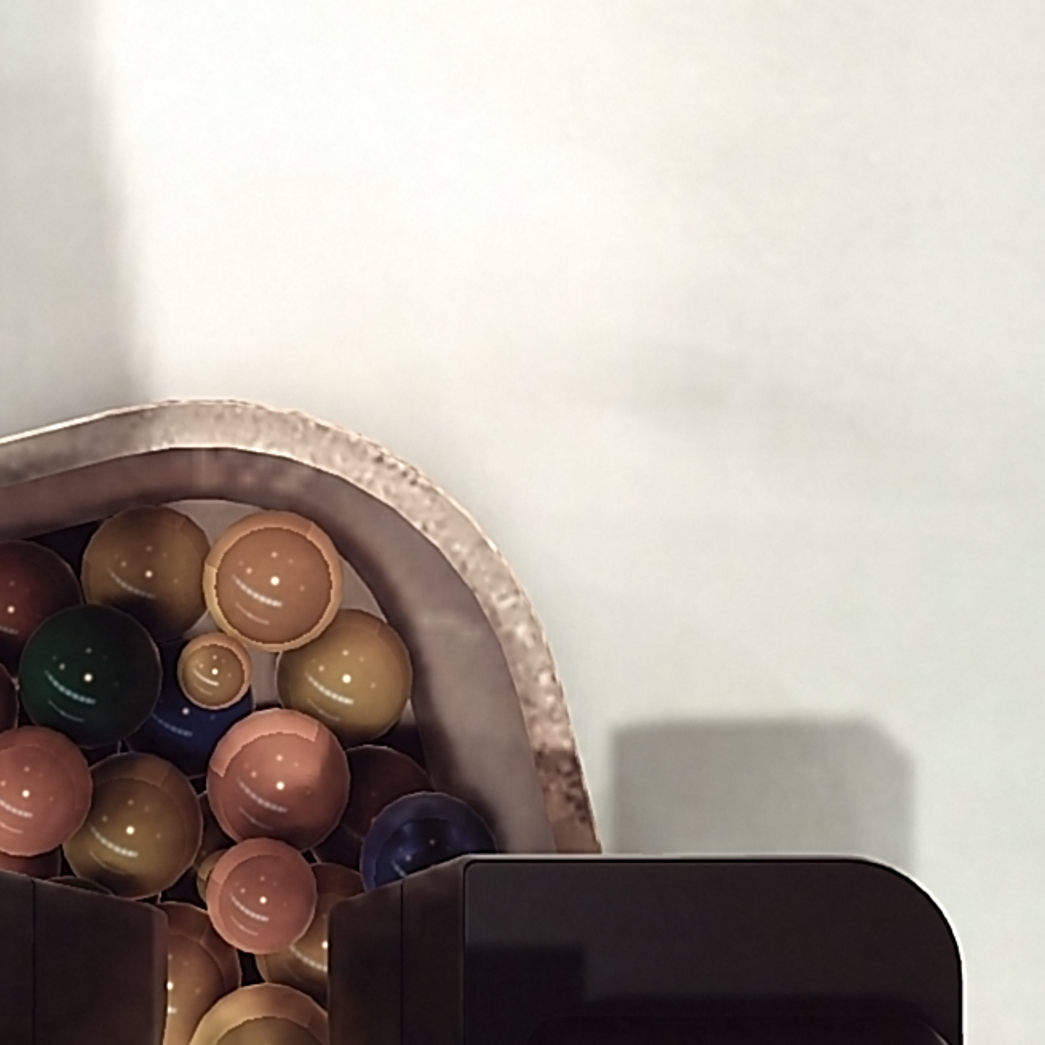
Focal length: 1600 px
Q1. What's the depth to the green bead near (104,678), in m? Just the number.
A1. 0.187

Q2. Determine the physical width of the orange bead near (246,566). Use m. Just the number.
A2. 0.017

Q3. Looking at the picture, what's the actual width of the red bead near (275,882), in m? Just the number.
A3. 0.012

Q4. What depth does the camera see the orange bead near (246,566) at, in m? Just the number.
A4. 0.193

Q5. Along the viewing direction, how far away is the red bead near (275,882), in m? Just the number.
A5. 0.180

